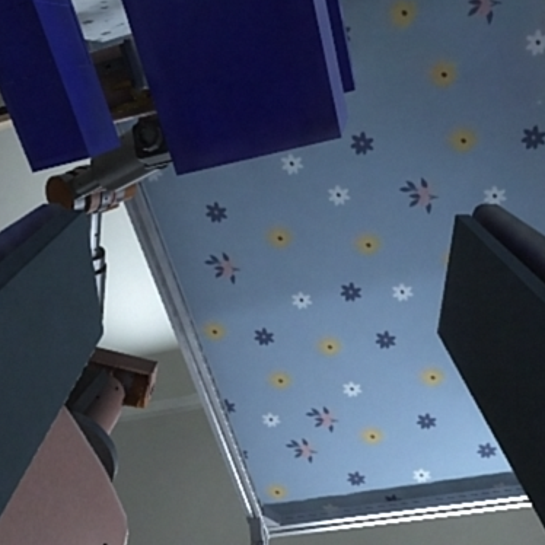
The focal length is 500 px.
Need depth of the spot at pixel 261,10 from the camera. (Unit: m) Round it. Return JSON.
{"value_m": 0.08}
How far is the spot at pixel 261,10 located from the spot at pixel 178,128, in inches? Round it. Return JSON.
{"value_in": 1}
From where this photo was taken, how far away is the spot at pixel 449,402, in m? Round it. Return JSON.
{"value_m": 1.04}
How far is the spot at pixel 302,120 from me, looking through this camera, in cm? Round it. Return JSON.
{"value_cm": 8}
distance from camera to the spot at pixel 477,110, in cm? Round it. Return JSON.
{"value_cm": 83}
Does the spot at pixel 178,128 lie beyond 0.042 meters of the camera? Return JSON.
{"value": true}
